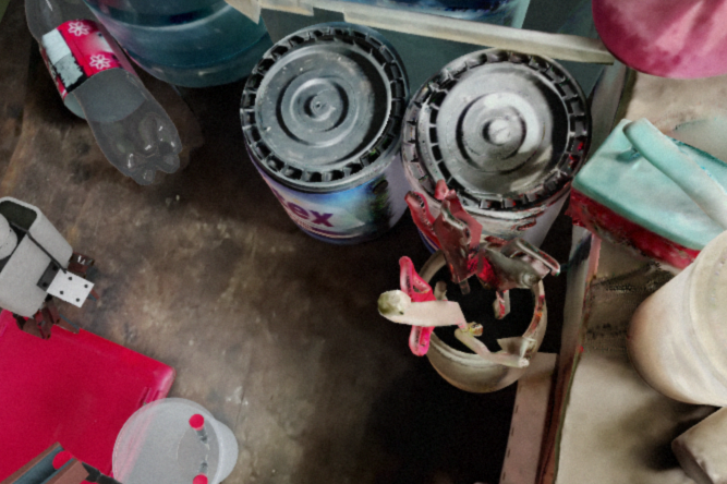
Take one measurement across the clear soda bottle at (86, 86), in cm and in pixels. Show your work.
Actual size ≈ 9.4 cm
Endpoints: (64, 102), (126, 59)
Size in pixels = √((126 - 64)² + (102 - 59)²) = 75 px
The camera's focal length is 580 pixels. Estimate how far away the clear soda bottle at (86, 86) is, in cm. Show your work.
Distance = focal length × actual size / size in pixels = 580 × 9.4 / 75 = 72.7 cm
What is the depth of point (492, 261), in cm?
42.4
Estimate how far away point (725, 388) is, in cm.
33.1
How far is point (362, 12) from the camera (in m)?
0.539
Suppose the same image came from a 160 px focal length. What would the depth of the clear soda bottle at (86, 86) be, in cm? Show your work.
Distance = focal length × actual size / size in pixels = 160 × 9.4 / 75 = 20.1 cm
